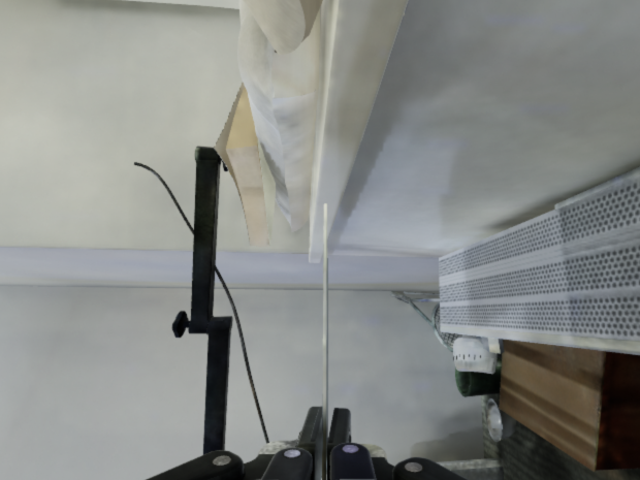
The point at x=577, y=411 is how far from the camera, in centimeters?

83.4

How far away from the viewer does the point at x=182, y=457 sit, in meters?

1.585

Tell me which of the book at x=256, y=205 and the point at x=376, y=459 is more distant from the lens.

book at x=256, y=205

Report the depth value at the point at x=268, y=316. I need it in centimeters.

169.3

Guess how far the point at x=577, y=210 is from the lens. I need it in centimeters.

30.6

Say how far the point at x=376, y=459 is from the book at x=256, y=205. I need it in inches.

14.0

